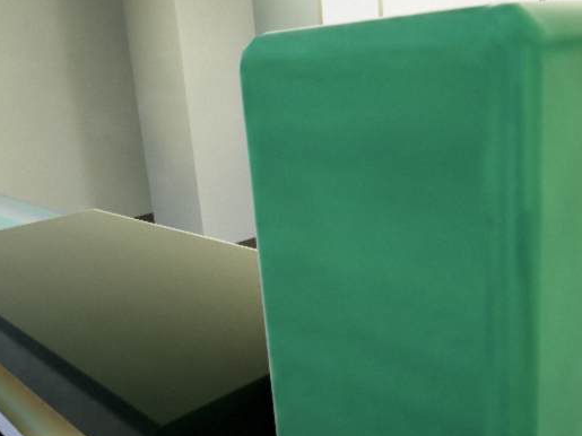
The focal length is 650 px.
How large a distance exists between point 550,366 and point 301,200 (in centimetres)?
14.4

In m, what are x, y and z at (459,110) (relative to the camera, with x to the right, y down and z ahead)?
(0.067, -0.043, 0.256)

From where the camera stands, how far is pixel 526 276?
0.260 metres

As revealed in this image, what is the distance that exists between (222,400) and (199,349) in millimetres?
80

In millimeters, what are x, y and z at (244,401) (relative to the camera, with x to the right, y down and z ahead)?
(-30, 117, 412)

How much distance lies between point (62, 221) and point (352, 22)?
74.9cm

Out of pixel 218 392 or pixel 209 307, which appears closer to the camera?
pixel 218 392

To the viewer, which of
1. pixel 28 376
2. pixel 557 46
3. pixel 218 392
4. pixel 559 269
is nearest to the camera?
pixel 557 46

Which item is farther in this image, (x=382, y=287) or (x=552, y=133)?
(x=382, y=287)

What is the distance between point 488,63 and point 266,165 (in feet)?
0.477

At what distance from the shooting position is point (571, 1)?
0.276 metres

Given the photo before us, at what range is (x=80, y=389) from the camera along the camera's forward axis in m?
0.452

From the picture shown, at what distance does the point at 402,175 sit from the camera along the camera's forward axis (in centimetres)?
28.4

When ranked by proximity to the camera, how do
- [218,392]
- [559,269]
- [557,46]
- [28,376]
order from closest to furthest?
[557,46] → [559,269] → [218,392] → [28,376]

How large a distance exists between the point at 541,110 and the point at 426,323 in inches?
4.18

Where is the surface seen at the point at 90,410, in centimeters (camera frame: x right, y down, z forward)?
(-13.8, 13.3, 44.6)

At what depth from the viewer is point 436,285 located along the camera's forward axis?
0.930 feet

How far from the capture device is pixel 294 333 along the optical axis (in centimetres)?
37.0

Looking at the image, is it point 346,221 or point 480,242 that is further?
point 346,221

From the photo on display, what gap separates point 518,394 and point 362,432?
0.101 meters

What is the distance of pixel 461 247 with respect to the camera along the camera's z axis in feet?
0.883

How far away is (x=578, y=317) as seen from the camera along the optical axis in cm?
29.4

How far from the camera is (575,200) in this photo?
0.277 meters
